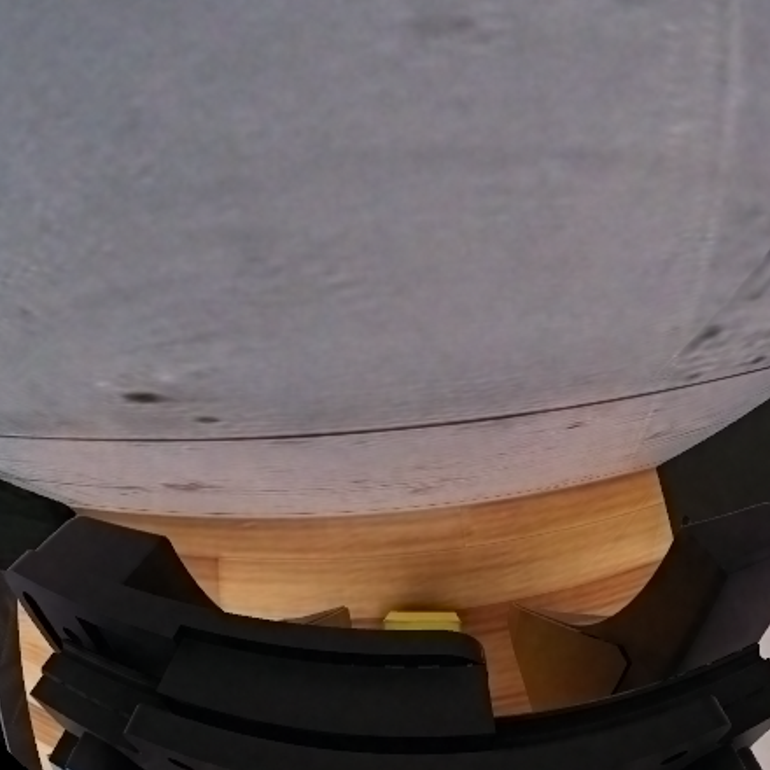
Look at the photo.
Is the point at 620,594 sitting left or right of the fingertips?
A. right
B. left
A.
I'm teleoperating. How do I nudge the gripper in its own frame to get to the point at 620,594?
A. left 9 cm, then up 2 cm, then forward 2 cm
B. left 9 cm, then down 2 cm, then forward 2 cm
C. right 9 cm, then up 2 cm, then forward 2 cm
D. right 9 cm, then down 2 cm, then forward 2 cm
D.
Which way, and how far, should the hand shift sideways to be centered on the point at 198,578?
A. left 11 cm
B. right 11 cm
A.
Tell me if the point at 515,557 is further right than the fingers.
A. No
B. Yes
B.
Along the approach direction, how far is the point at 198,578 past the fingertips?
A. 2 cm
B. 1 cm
A.
